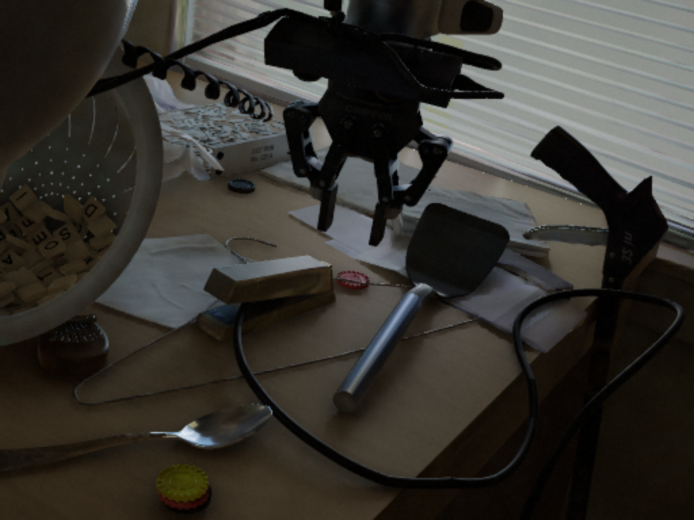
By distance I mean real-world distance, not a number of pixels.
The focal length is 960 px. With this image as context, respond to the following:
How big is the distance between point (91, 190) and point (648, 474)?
35.53 inches

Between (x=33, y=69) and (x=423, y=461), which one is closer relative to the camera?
(x=33, y=69)

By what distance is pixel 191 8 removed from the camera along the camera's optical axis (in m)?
1.542

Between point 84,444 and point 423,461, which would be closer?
point 84,444

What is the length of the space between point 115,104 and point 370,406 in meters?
0.316

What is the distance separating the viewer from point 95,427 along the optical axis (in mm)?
667

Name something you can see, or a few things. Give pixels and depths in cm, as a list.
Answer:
- black spatula (456, 248): 96.8 cm
- silver metal spoon (233, 431): 67.6 cm
- white paper (488, 299): 92.0 cm

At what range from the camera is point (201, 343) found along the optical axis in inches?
31.07

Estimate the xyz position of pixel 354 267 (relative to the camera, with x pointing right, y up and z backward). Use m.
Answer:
(0.007, -0.007, -0.965)

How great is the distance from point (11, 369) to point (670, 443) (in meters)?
0.938

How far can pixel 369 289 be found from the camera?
3.034ft

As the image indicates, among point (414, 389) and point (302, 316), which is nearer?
point (414, 389)

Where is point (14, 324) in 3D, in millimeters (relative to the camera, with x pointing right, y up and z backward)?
(-232, -45, -673)

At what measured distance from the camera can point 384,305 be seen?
898 mm

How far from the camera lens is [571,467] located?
1281 mm

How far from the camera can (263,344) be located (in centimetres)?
80.1

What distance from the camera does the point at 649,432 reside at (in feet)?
4.380

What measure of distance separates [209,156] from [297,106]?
0.312 m
